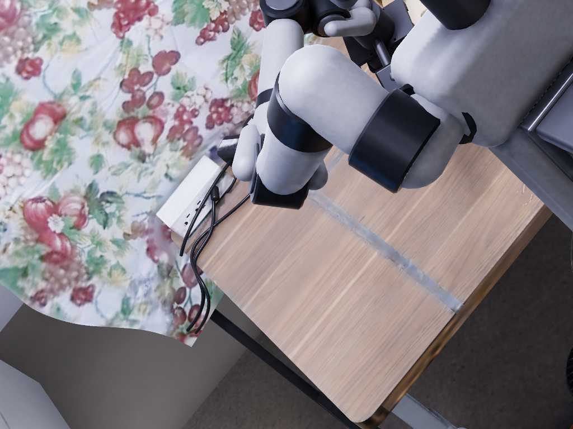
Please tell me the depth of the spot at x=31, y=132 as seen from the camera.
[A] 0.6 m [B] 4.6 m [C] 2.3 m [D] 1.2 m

[C]

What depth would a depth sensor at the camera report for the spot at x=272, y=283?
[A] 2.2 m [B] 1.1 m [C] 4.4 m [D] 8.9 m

[A]

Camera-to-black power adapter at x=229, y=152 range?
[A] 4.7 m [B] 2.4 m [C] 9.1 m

[B]

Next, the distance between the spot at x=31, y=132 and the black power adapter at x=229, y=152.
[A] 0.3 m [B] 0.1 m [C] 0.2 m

[A]

